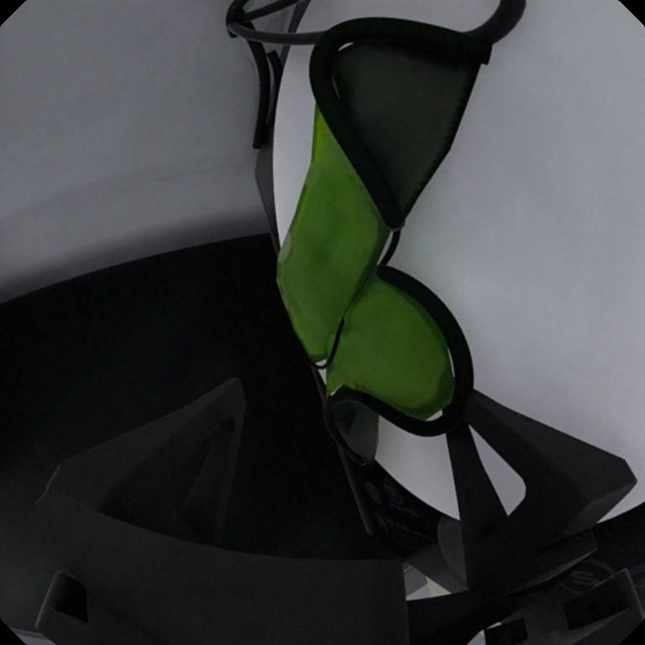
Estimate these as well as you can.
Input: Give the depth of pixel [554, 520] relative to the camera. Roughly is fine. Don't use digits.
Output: four centimetres
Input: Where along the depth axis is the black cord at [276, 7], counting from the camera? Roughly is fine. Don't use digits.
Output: ten centimetres
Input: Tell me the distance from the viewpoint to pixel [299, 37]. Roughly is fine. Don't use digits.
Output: nine centimetres
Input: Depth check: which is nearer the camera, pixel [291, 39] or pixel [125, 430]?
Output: pixel [291, 39]
